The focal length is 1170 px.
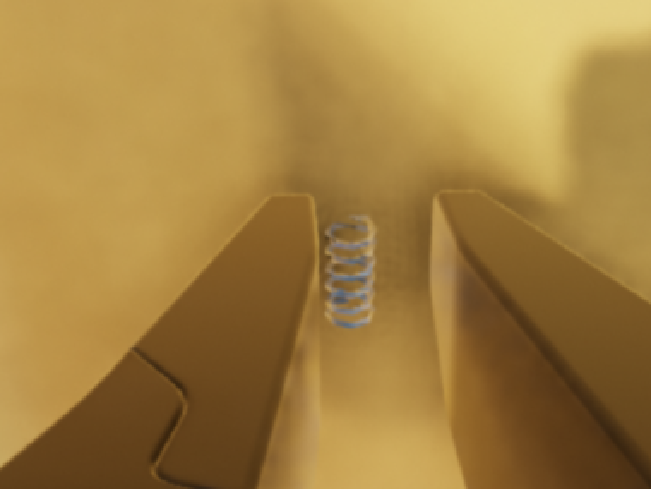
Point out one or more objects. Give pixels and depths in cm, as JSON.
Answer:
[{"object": "coil spring", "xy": [331, 306], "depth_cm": 12.1}]

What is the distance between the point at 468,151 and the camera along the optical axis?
114 mm

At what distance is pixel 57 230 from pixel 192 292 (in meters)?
0.038

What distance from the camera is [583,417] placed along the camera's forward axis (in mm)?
71

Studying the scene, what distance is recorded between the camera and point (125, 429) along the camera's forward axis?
0.218ft

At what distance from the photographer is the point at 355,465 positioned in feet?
0.459

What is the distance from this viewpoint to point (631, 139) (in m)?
0.114

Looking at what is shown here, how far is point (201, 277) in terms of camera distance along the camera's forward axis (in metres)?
0.088

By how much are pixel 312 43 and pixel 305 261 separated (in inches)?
1.00

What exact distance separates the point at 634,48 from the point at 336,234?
0.033m

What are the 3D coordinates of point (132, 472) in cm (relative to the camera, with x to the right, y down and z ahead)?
(-1.0, 1.2, 6.2)

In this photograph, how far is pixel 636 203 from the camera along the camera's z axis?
0.389ft

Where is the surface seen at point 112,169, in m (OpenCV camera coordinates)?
(-0.021, -0.007, 0.114)

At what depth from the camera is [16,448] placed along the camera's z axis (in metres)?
0.137
